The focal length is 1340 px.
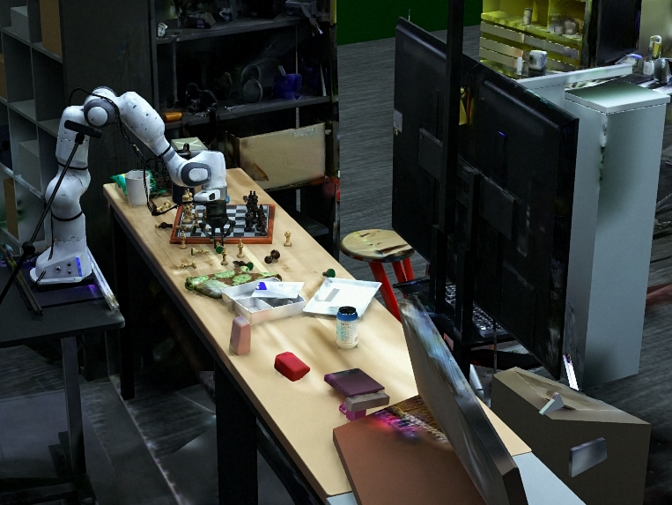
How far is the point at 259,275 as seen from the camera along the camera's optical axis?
460.8 centimetres

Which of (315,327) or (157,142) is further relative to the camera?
(157,142)

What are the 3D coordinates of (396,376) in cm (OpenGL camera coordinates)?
(18.1, -37.0, -400.0)

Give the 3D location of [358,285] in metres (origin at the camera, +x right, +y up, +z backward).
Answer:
(0.078, -0.112, -4.598)

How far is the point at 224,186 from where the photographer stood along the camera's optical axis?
483.2 centimetres

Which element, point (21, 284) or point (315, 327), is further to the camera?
point (21, 284)

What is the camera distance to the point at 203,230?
15.904 feet

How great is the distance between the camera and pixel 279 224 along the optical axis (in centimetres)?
512.4

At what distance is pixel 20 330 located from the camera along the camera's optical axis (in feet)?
14.975

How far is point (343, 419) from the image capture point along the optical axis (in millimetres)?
3761

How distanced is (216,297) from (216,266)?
0.286 m

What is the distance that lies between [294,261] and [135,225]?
0.699 metres

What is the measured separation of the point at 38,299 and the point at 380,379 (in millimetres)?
1440

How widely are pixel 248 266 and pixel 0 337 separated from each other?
87.6 cm

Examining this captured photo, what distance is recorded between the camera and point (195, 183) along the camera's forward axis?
477.0cm

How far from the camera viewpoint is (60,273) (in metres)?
4.852

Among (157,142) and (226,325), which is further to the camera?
(157,142)
